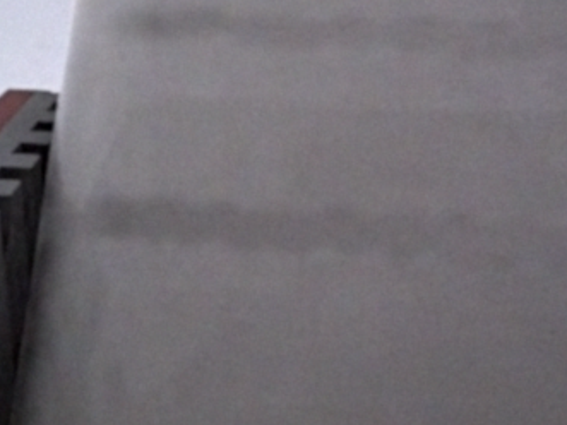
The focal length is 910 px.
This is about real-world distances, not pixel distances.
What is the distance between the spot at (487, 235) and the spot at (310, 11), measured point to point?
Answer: 1.8 centimeters.
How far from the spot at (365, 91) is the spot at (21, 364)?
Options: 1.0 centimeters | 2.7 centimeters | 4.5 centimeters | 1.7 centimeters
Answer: 2.7 centimeters
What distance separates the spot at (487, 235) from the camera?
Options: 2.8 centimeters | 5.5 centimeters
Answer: 5.5 centimeters
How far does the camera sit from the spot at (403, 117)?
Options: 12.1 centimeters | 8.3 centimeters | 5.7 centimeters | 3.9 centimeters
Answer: 5.7 centimeters
